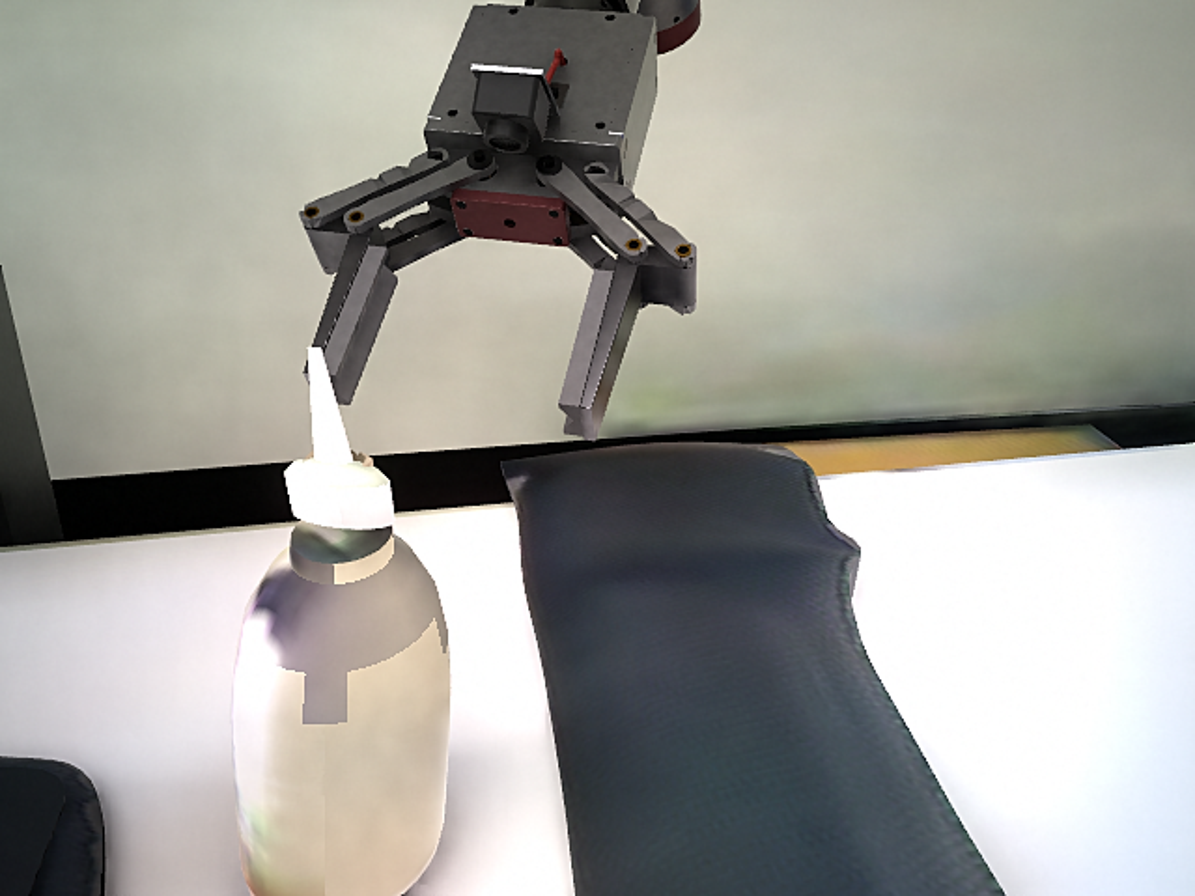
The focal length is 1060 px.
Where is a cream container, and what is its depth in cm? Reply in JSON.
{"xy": [314, 762], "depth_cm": 27.4}
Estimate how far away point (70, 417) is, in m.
1.696
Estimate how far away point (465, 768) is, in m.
0.370
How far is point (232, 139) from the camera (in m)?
1.560
